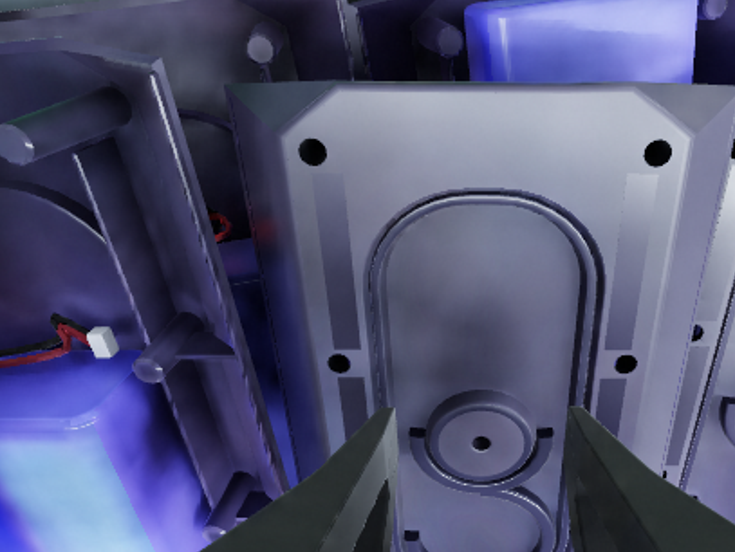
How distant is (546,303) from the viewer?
0.136 meters

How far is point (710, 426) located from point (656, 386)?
1.83 inches

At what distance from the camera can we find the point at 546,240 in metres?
0.129

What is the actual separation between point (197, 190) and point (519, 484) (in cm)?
10.6

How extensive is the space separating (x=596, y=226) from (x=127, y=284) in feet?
0.314

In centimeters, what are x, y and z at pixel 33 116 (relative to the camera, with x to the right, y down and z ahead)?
(-5.2, -2.5, 11.1)

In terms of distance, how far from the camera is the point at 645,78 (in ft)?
0.474

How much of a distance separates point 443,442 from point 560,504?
4.0cm

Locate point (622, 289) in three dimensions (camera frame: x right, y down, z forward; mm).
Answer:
(55, 3, 126)

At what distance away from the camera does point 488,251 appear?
0.132 metres

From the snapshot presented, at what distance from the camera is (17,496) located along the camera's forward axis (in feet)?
0.474

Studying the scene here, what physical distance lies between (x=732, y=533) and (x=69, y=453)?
12.2cm

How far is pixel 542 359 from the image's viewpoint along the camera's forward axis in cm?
14.2

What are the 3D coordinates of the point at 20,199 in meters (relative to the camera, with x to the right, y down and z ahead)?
(-0.068, -0.015, 0.141)

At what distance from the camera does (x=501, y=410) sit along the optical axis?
0.146 m

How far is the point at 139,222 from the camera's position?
5.50 inches

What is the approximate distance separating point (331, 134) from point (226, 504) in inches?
3.87

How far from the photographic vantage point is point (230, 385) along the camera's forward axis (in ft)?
0.517
